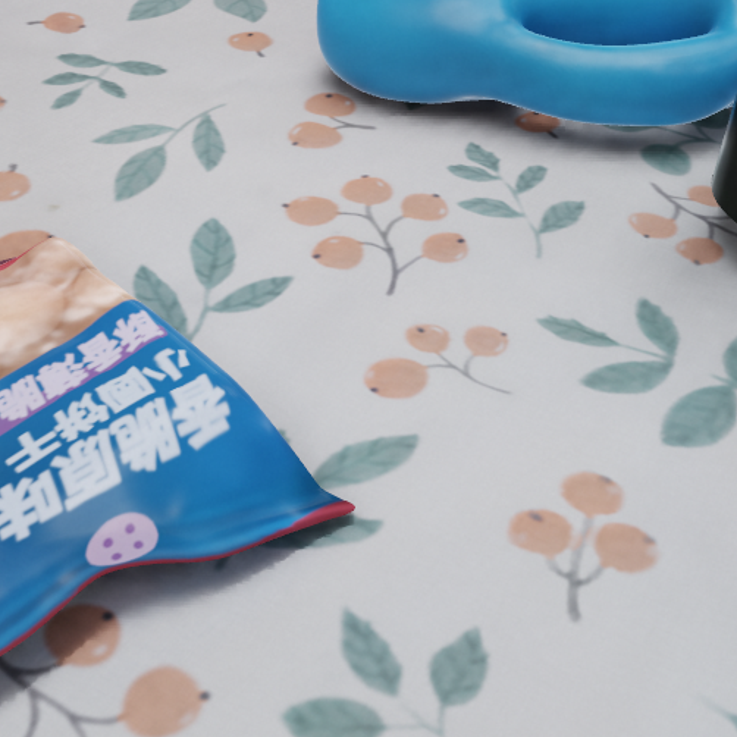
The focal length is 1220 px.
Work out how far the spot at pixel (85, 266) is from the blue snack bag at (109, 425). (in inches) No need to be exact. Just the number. 3
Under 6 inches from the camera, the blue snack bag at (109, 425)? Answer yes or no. no
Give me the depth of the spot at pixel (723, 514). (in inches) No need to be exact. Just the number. 15
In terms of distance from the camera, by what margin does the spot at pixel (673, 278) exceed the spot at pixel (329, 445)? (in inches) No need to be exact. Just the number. 3
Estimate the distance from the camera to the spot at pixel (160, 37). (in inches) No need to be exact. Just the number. 25
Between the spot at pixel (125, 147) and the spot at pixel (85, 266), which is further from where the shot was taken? spot at pixel (125, 147)
